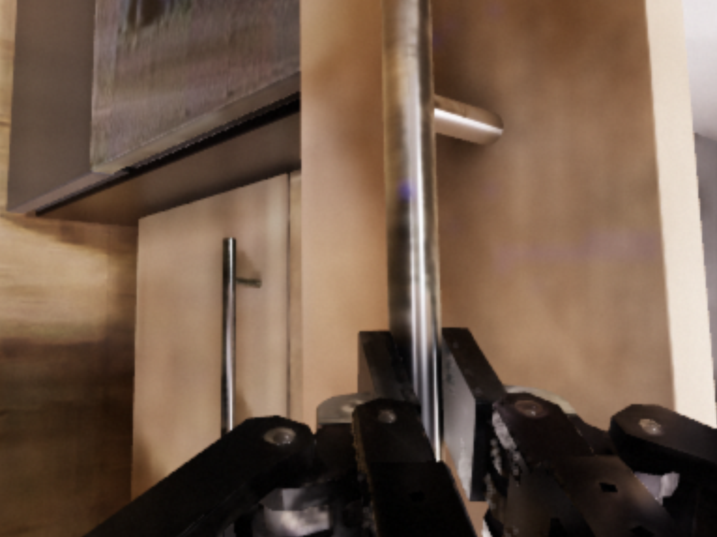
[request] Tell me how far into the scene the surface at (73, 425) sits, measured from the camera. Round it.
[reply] About 0.88 metres.
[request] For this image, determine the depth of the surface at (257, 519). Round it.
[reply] About 0.12 metres.
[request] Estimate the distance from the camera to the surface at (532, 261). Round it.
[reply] About 0.18 metres.
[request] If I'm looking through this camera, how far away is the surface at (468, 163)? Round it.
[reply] About 0.20 metres.
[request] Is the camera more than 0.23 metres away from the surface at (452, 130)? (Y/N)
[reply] N.
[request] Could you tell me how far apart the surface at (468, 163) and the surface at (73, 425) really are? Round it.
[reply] About 0.81 metres.
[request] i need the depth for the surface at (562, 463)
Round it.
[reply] About 0.10 metres.
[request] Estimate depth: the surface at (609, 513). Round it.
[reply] About 0.09 metres.
